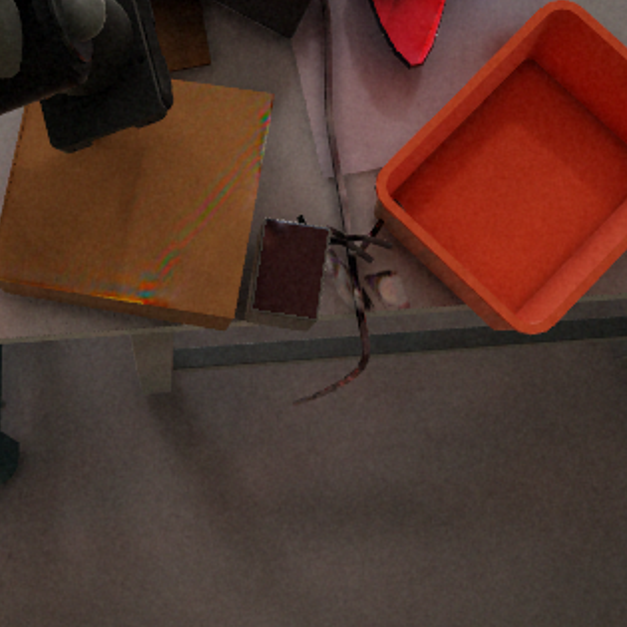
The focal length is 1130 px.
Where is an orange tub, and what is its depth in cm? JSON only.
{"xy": [522, 233], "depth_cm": 76.5}
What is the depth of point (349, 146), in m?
0.78
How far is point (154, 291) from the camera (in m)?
0.71
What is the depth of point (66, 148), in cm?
61.2
